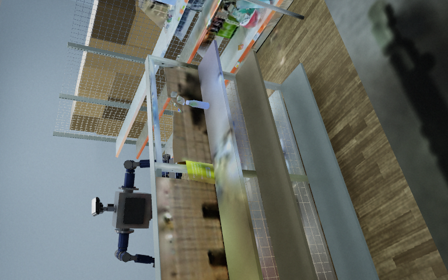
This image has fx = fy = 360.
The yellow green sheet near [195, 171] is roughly 0.13 meters across.
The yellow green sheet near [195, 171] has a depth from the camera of 2.25 meters.
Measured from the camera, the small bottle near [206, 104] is 2.50 meters away.
